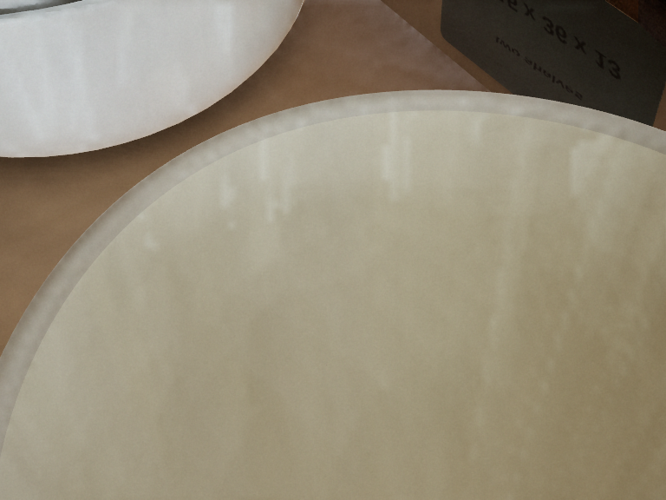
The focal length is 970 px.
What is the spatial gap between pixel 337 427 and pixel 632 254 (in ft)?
0.179

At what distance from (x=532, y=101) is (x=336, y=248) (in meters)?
0.031

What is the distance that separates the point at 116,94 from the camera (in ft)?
0.839

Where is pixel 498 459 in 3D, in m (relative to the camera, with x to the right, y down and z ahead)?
(0.026, 0.033, 0.154)

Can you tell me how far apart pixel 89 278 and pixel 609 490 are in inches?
3.38

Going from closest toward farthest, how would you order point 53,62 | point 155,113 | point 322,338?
point 322,338, point 53,62, point 155,113

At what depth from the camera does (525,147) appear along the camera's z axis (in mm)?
113

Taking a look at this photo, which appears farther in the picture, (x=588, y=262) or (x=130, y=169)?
(x=130, y=169)

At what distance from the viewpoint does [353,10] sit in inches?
13.14

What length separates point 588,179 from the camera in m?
0.113

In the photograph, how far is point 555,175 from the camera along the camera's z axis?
0.115 meters

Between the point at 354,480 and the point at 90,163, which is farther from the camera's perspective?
the point at 90,163

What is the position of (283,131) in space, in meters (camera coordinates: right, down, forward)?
(-0.006, -0.013, 0.109)

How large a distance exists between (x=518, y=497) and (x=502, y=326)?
0.129ft

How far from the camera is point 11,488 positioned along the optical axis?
8.4 centimetres

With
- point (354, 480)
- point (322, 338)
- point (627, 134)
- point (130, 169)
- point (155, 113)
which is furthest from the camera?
point (130, 169)

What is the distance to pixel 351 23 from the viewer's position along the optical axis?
330 millimetres

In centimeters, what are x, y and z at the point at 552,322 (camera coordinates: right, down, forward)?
(3.0, 1.0, 13.0)

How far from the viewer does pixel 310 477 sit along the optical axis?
15.4cm

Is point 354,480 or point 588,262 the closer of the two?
point 588,262

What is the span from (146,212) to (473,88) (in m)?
0.221

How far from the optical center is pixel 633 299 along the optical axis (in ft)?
0.395

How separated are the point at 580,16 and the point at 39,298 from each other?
7.79 inches
